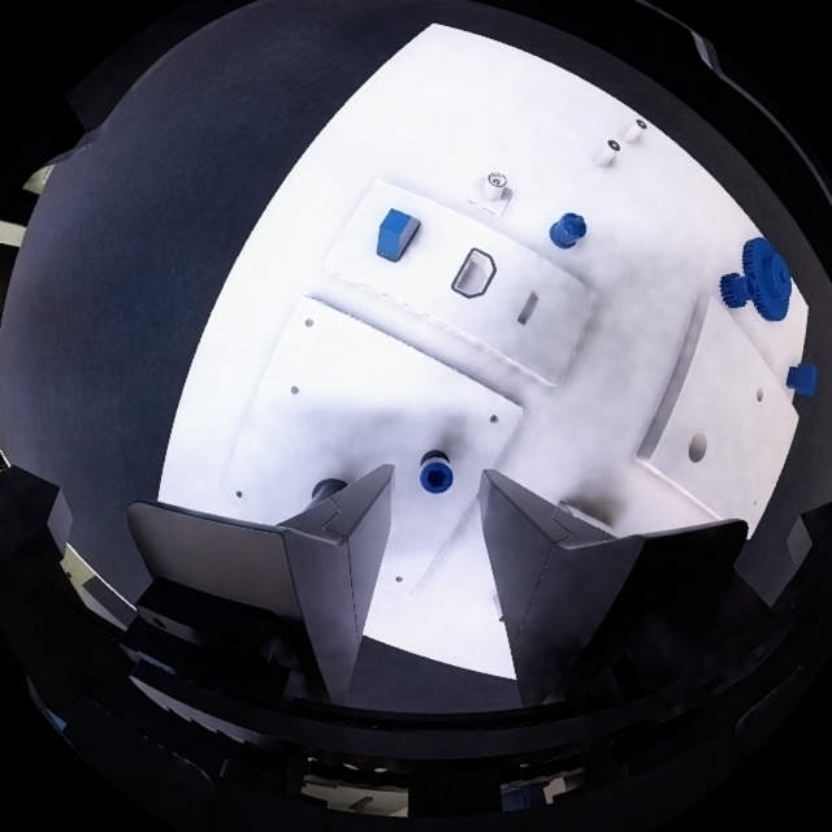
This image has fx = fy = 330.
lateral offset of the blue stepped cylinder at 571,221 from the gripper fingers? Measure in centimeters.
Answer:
right: 6.2
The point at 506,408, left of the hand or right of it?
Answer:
right
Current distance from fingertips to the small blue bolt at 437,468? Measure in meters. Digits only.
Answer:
0.014
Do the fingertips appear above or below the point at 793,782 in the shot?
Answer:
above
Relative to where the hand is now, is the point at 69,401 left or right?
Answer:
left
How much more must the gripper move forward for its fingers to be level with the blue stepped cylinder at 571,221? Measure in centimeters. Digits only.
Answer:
4.7
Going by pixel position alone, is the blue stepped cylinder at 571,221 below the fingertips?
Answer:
no
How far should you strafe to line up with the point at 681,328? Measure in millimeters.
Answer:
right: 140
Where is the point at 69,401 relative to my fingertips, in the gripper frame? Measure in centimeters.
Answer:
left: 28.5 / up: 1.7 / forward: 5.1
